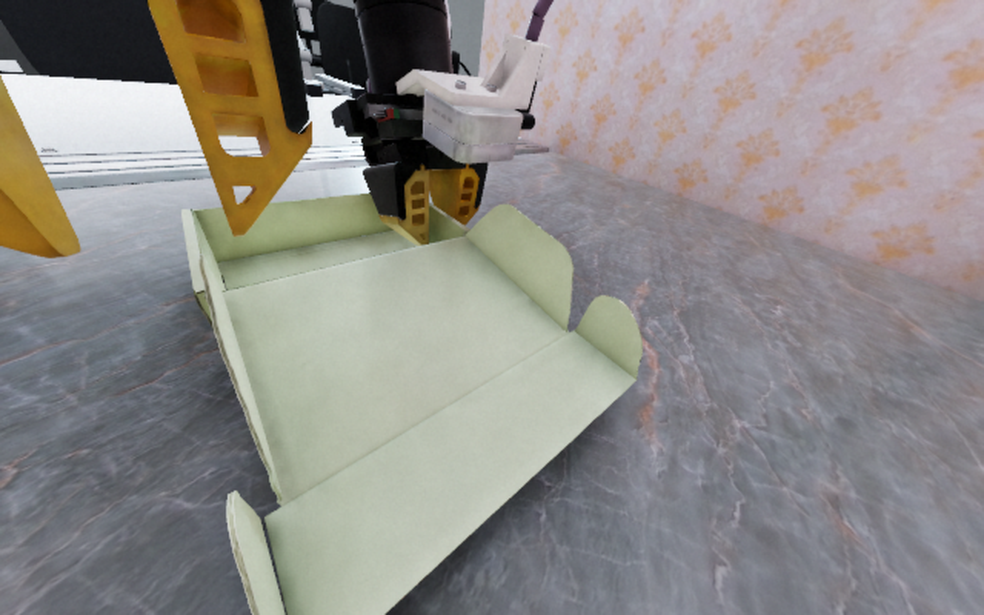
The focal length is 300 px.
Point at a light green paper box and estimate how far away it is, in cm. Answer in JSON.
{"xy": [388, 357], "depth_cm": 13.1}
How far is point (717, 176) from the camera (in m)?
0.525
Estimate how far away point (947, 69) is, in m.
0.344
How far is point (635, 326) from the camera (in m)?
0.140
